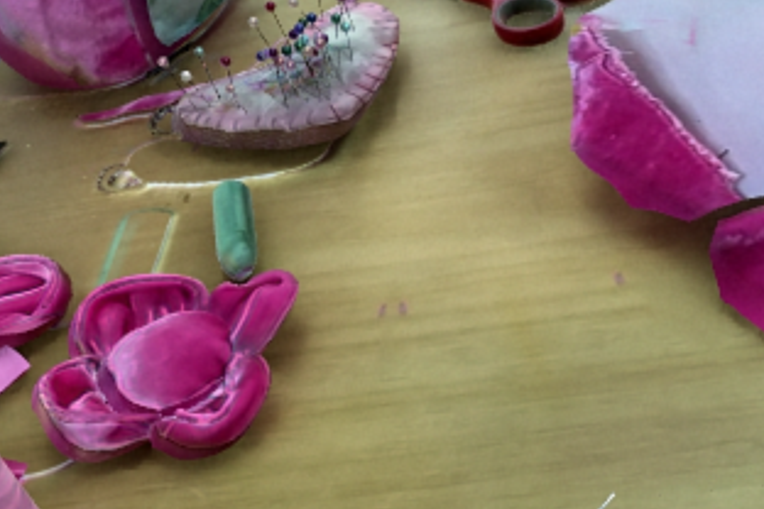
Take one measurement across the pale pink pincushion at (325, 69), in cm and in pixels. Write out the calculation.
True size ≈ 8.8 cm
Opposite edges: (208, 144), (399, 22)
Size in pixels = √((399 - 208)² + (144 - 22)²) = 227 px
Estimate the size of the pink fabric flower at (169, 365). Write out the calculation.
True size ≈ 6.5 cm
Opposite edges: (51, 369), (266, 363)
Size in pixels = √((266 - 51)² + (369 - 363)²) = 215 px
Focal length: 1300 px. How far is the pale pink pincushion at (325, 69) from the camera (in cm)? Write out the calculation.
Depth = focal length × true size / size in pixels = 1300 × 8.8 / 227 = 50.4 cm
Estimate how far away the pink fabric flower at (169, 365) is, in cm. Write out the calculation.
Depth = focal length × true size / size in pixels = 1300 × 6.5 / 215 = 39.3 cm
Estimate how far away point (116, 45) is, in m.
0.547
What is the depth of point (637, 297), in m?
0.386
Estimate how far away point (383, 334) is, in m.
0.399
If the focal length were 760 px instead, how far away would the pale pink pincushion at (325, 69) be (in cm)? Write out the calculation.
Depth = focal length × true size / size in pixels = 760 × 8.8 / 227 = 29.5 cm
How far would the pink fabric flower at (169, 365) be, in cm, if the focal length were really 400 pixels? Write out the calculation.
Depth = focal length × true size / size in pixels = 400 × 6.5 / 215 = 12.1 cm
